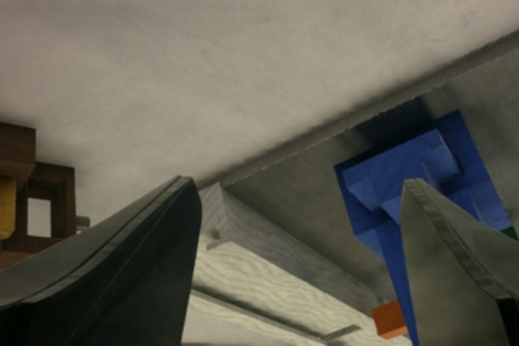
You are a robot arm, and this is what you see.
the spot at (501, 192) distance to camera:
336 mm
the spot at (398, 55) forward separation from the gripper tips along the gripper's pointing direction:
86 mm
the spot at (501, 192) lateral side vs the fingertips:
right
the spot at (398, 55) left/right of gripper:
right
